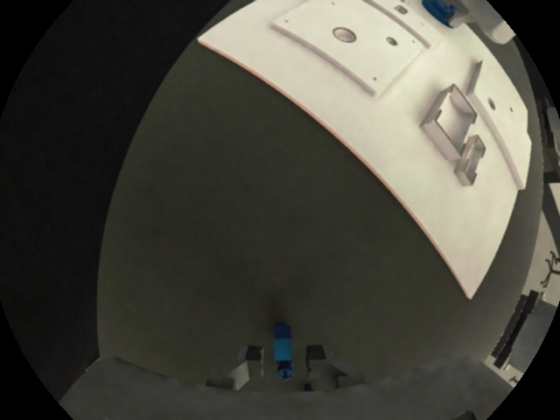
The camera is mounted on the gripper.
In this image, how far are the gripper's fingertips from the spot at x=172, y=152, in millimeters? 165 millimeters.
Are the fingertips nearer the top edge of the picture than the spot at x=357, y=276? No.
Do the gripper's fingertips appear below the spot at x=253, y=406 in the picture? No.
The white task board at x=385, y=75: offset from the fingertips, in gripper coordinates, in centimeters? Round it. 8 centimeters right / 20 centimeters up / 1 centimeter forward.
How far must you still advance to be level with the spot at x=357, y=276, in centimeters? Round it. 3 centimeters.
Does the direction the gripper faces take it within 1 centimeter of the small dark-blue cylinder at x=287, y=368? No.
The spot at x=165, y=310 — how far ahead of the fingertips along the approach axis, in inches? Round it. 1 inch.
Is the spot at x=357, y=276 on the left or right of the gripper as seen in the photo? Right.
